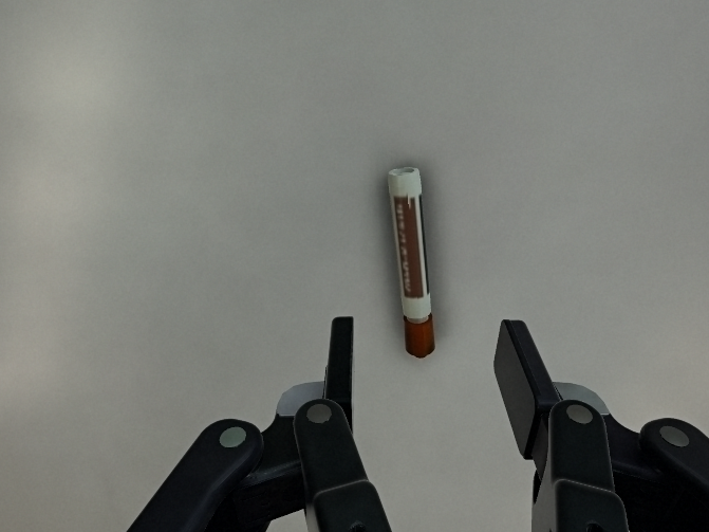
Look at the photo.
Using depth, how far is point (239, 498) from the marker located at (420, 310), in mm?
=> 189mm
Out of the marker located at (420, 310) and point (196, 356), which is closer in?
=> The marker located at (420, 310)
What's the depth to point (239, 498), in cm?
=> 10.0cm
